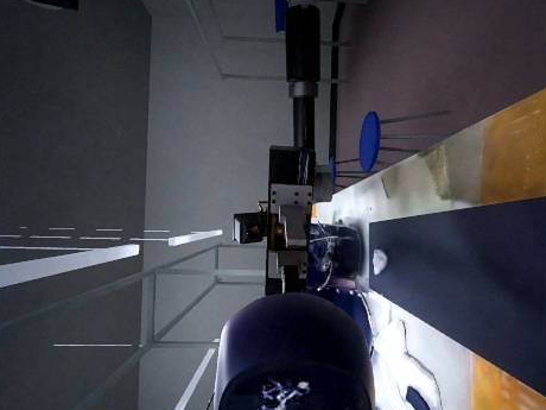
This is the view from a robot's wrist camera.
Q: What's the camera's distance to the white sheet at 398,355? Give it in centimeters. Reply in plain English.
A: The depth of the white sheet at 398,355 is 30 cm.
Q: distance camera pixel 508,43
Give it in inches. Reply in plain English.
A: From the viewpoint of this photo, pixel 508,43 is 43 in away.
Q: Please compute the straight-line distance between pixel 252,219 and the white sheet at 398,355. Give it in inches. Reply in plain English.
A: The distance separating pixel 252,219 and the white sheet at 398,355 is roughly 9 in.
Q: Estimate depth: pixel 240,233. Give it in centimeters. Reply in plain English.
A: Looking through the camera, pixel 240,233 is about 27 cm away.
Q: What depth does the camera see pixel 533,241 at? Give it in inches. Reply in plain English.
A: The camera sees pixel 533,241 at a depth of 5 in.
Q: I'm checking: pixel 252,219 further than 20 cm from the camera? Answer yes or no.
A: yes
